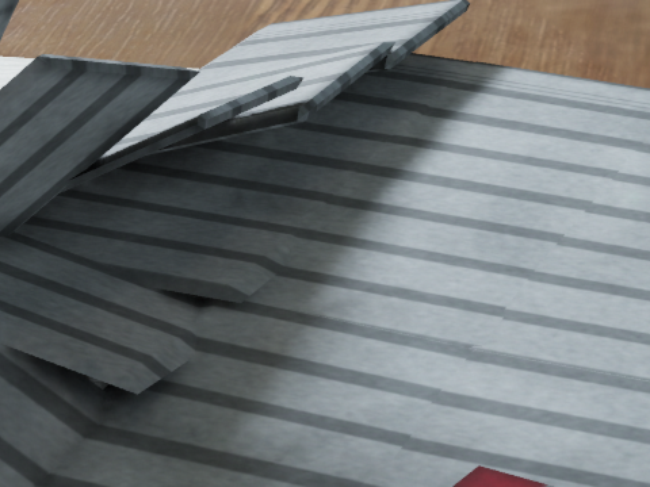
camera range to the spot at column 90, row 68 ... 682 millimeters
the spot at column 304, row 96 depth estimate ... 808 millimeters
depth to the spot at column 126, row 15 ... 1244 millimeters
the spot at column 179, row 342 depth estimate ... 707 millimeters
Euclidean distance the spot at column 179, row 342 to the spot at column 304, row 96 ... 124 millimeters
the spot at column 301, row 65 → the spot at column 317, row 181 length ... 52 millimeters
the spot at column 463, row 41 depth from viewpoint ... 1220 millimeters
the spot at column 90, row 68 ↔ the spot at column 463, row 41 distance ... 552 millimeters
